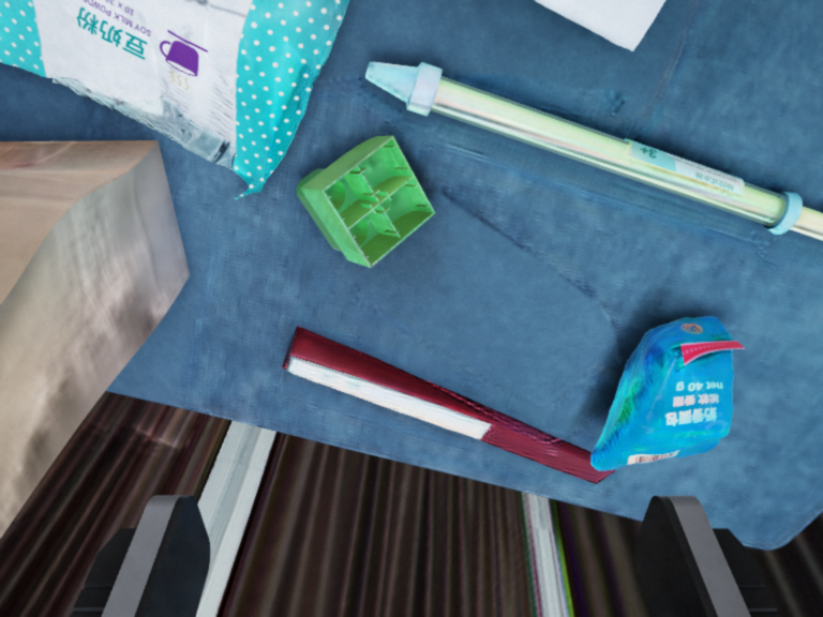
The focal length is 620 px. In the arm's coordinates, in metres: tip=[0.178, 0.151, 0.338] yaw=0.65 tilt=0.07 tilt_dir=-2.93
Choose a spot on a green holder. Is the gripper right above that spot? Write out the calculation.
Green holder: at (356, 202)
Spot straight below the gripper: (446, 68)
Gap right in the picture ~ -0.060 m
Gap up in the picture ~ -0.086 m
Picture right, in the arm's axes = (cos(yaw), sin(yaw)) = (cos(0.65), sin(0.65)) = (0.796, 0.605)
Picture up, in the arm's axes = (-sin(yaw), cos(yaw)) = (-0.605, 0.796)
Move = gap right * picture right + gap up * picture up = -0.060 * (0.796, 0.605) + (-0.086) * (-0.605, 0.796) = (0.004, -0.105) m
Goal = tip + move = (0.178, 0.151) + (0.004, -0.105) = (0.182, 0.046) m
Distance to move = sqrt(0.004**2 + (-0.105)**2) = 0.105 m
Lined up (within 0.02 m)? 0.105 >= 0.02, so no
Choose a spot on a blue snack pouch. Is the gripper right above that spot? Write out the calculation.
Blue snack pouch: at (694, 392)
Spot straight below the gripper: (446, 68)
Gap right in the picture ~ 0.183 m
Gap up in the picture ~ -0.199 m
Picture right, in the arm's axes = (cos(yaw), sin(yaw)) = (cos(0.65), sin(0.65)) = (0.796, 0.605)
Picture up, in the arm's axes = (-sin(yaw), cos(yaw)) = (-0.605, 0.796)
Move = gap right * picture right + gap up * picture up = 0.183 * (0.796, 0.605) + (-0.199) * (-0.605, 0.796) = (0.266, -0.048) m
Goal = tip + move = (0.178, 0.151) + (0.266, -0.048) = (0.444, 0.103) m
Distance to move = sqrt(0.266**2 + (-0.048)**2) = 0.270 m
Lined up (within 0.02 m)? 0.270 >= 0.02, so no
